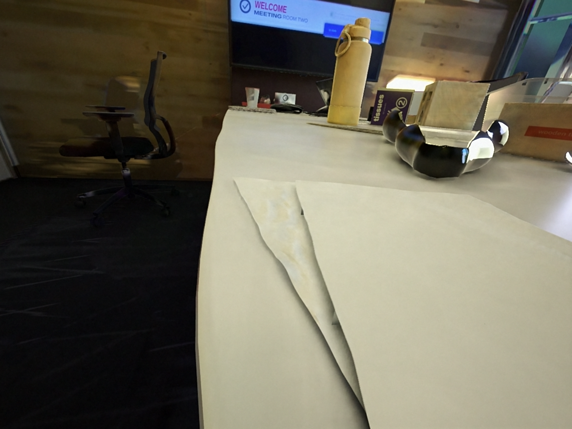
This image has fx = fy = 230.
Prompt: How long would a straight line from pixel (168, 353) to pixel (325, 205) be (m)?
Response: 0.937

Prompt: What is the distance between the camera and pixel (168, 353) (m)?
Response: 0.774

Prompt: Give me the range from the camera to the chair near (82, 149). Give it in m.
Response: 1.314

Prompt: How far is the water bottle near (357, 64) from me, looking through this camera (m)?
Response: 0.606

Prompt: Distance of pixel (187, 272) from the lens (m)?
Response: 1.143

Prompt: Need depth of pixel (384, 116) from the camera. Give it in m.
Response: 0.758

